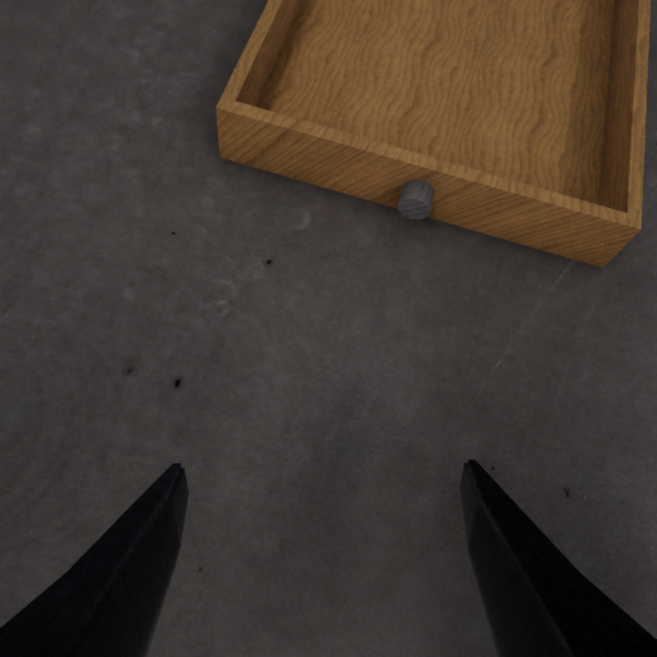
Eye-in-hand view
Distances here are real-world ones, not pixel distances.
distance from the spot at pixel column 376, row 429 to the spot at pixel column 340, row 27? No need to be exact.
Answer:
~11 inches.
distance from the spot at pixel column 384, row 392 to the spot at pixel column 433, row 141? No need to be exact.
Answer:
~7 inches.
distance from the spot at pixel column 521, row 244 to the spot at pixel column 134, row 150? No need to be exact.
Answer:
~9 inches.
Along the optical axis, what's the offset from the spot at pixel column 376, row 429 to the spot at pixel column 134, row 150? No need to be exact.
Answer:
~2 inches.
